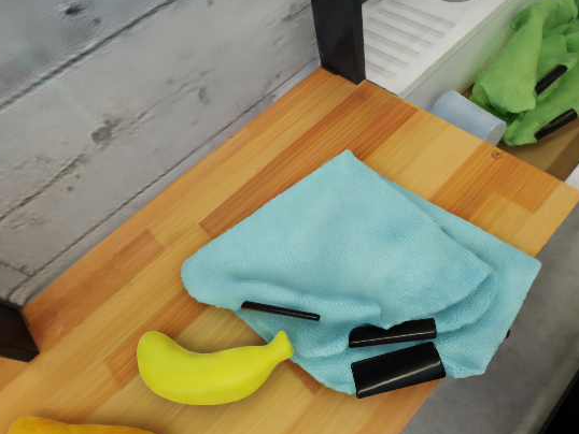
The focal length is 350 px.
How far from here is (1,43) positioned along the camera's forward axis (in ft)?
0.611

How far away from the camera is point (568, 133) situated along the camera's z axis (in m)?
0.350

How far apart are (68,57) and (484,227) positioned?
0.914 feet

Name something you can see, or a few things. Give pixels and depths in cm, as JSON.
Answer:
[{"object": "yellow banana", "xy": [227, 370], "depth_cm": 19.2}, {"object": "green towel", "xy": [549, 49], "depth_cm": 39.8}, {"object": "blue towel", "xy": [446, 291], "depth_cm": 20.7}]

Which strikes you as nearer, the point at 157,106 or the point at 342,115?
the point at 157,106

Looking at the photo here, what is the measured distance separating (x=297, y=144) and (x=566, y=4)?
40.9 centimetres

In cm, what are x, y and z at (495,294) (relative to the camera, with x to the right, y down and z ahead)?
(12.4, 4.7, 20.5)

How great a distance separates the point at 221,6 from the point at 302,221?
16.0 centimetres

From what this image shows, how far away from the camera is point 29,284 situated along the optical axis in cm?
26.9

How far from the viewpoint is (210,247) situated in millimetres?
250

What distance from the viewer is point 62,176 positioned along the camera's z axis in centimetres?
24.4

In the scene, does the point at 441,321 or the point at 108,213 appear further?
the point at 108,213

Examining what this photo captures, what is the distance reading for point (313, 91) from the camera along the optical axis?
0.330 meters

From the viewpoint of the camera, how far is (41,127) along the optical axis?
0.719 feet

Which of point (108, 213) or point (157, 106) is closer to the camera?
point (157, 106)

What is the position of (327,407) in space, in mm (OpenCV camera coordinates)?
(22, 109, 201)

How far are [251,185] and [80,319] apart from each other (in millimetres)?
157

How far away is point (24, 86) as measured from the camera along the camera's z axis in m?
0.202
